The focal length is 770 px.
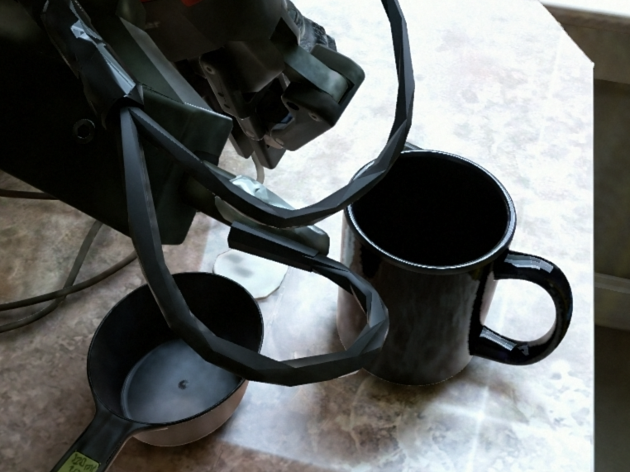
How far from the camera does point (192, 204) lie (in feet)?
0.654

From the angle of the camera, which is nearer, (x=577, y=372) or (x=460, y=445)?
(x=460, y=445)

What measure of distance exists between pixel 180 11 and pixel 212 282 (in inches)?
7.45

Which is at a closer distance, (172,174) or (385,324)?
(385,324)

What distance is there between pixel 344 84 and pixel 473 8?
434 mm

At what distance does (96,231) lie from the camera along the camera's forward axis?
470 mm

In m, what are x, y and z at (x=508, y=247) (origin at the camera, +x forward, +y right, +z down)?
(0.359, 0.090, 0.005)

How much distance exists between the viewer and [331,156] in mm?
540

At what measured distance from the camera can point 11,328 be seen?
1.378ft

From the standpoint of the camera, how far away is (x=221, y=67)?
0.298 meters

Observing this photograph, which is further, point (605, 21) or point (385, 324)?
point (605, 21)

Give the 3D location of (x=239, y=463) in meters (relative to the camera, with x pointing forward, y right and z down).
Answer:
(0.378, -0.037, 0.112)

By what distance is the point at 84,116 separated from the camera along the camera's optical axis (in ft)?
0.650

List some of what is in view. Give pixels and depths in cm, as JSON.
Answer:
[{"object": "dark brown cable", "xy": [64, 291], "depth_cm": 43.6}]

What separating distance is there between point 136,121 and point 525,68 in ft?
1.704

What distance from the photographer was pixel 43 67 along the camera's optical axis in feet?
0.670

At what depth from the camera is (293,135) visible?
0.328m

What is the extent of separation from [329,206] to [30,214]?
0.362m
